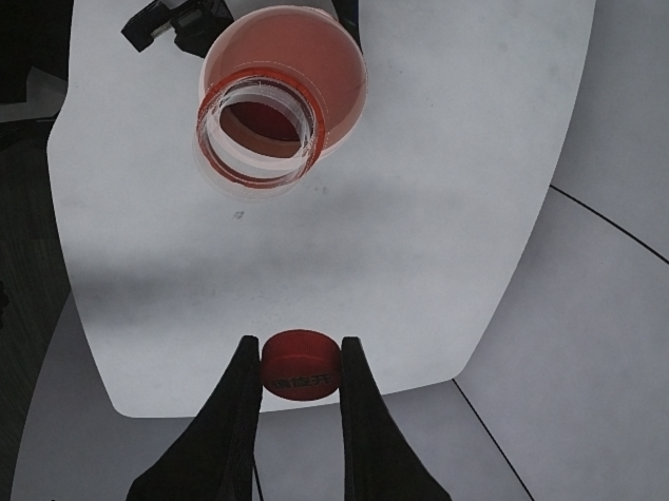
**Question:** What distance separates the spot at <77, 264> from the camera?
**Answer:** Roughly 29.2cm.

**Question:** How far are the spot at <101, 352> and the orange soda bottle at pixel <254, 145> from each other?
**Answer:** Approximately 37.1cm.

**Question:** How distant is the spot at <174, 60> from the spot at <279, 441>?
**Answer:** It's about 51.8cm.

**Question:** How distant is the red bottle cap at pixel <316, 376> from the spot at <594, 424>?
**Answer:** Looks like 48.5cm.

